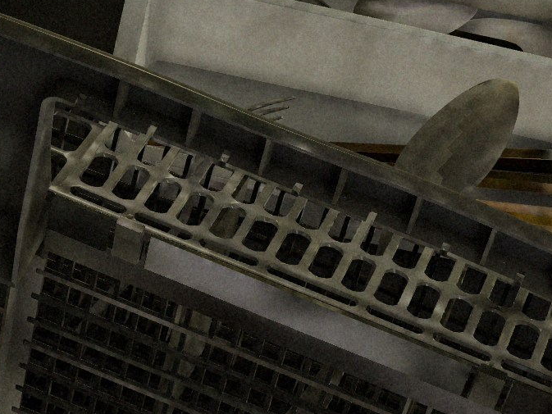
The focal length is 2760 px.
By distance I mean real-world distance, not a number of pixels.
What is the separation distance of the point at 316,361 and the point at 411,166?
0.155 meters

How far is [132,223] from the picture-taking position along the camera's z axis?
3.079 ft

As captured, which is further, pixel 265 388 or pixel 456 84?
pixel 456 84

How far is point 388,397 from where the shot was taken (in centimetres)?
107.0

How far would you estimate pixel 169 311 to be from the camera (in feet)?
3.523

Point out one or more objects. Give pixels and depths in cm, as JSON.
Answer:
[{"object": "chopstick", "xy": [546, 181], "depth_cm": 117.8}, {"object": "metal spoon", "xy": [468, 152], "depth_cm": 97.1}]

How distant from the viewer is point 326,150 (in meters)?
0.859

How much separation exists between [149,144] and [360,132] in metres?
0.094

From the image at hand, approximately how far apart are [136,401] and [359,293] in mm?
150

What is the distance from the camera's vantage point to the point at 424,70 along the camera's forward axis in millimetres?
1182

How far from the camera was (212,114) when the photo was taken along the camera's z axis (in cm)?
86.2

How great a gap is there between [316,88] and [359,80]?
2.0 cm

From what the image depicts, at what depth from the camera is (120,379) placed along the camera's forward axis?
1.007 meters

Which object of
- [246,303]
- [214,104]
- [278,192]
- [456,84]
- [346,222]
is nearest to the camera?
[214,104]

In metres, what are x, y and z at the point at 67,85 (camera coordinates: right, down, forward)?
(-0.067, -0.039, 0.888)

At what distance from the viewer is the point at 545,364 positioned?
1.132 metres

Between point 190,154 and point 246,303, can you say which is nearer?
point 246,303

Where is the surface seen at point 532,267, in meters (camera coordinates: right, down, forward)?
(0.081, 0.019, 0.873)
